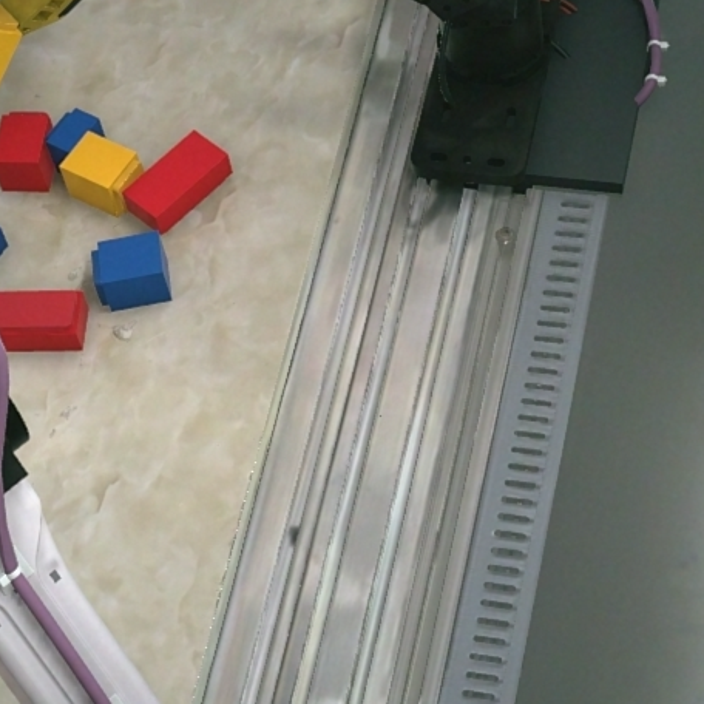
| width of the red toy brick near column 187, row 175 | 0.04m |
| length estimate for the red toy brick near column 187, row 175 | 0.07m |
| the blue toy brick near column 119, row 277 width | 0.05m |
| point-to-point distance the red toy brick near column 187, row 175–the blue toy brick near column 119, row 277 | 0.09m |
